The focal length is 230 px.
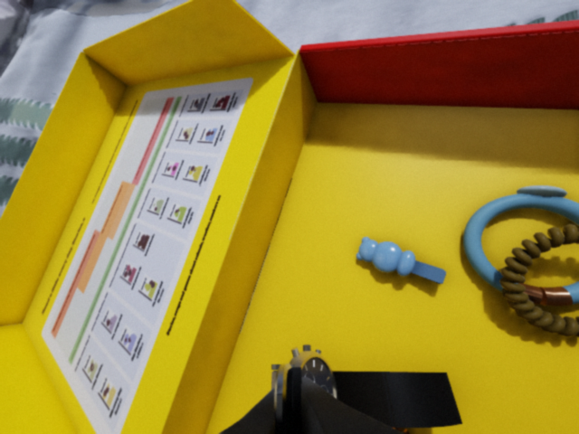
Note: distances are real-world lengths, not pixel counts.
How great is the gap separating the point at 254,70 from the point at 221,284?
0.172 metres

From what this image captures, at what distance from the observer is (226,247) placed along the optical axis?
15.8 centimetres

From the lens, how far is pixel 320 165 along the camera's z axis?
20.7 centimetres

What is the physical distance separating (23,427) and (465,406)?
307 millimetres

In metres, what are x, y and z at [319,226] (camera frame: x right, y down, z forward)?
(0.025, 0.008, 0.194)

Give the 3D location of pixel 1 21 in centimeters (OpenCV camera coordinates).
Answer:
(-56.7, -38.5, 45.9)

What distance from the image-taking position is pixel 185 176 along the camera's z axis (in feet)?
0.662

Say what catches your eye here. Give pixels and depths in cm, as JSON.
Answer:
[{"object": "brown coil hair tie", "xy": [520, 306], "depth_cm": 12.4}, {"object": "blue hair clip", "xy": [371, 249], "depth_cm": 16.6}, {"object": "light blue bangle", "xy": [473, 234], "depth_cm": 14.5}]

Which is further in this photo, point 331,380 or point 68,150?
point 68,150

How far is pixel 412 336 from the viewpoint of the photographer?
153 millimetres

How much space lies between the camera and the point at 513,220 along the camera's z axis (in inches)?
5.77

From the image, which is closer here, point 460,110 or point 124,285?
point 460,110

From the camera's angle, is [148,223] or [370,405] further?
[148,223]

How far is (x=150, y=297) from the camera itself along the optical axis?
0.182 meters

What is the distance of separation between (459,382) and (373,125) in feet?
0.615

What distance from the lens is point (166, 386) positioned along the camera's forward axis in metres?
0.152

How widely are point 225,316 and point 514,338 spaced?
0.596 ft

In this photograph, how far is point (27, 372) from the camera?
0.721ft
